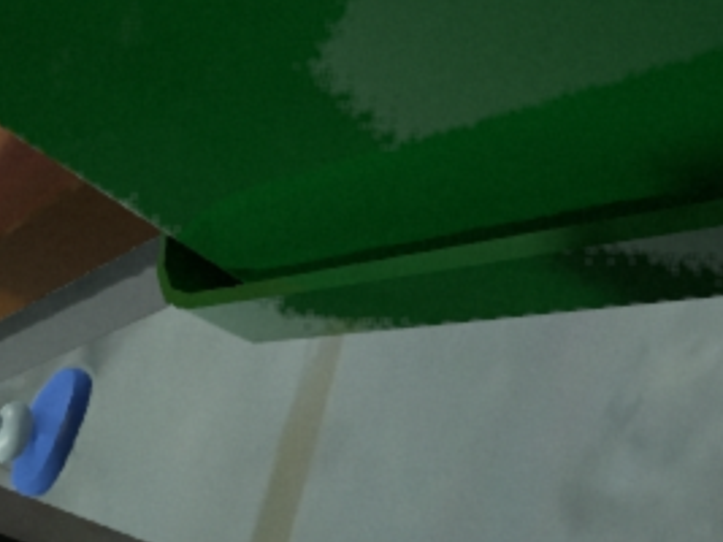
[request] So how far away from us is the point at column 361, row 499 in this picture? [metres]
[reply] 1.959 m
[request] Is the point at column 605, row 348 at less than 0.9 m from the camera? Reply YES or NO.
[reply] NO
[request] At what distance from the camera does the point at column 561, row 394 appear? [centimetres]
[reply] 169.5 cm
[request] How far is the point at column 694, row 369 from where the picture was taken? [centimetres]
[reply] 152.6 cm
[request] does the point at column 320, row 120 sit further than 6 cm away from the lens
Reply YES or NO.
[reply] YES
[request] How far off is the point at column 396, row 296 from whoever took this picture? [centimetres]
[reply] 12.2 cm
